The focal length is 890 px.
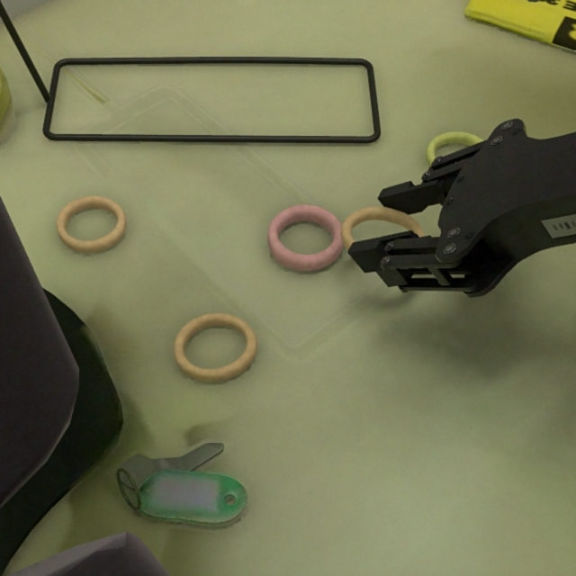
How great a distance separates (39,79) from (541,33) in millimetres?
323

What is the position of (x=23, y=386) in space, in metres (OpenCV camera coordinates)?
(-0.028, 0.011, 0.095)

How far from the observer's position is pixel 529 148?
0.388 m

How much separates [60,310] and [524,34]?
1.161 ft

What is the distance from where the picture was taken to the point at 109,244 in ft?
1.577

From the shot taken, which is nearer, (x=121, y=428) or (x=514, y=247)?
(x=514, y=247)

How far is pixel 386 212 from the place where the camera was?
456mm

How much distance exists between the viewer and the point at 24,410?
0.310 feet

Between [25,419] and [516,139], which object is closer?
[25,419]

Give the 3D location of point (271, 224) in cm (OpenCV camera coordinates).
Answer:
(-0.9, -3.4, 48.1)

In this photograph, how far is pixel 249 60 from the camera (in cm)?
57.3

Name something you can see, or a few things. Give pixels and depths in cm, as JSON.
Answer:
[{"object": "black wire rack", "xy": [82, 60], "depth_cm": 57.3}, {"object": "pink ring", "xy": [335, 247], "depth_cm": 47.2}, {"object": "yellow-green ring", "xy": [438, 140], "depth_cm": 52.5}, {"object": "green key tag", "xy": [173, 489], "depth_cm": 39.5}, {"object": "beige ring", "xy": [400, 217], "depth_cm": 45.4}]

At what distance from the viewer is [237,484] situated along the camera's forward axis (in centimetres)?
39.6

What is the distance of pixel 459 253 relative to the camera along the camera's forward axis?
36.6cm

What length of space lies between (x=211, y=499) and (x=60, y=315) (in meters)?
0.126

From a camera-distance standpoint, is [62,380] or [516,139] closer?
[62,380]

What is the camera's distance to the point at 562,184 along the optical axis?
0.355 m

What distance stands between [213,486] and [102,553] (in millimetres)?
330
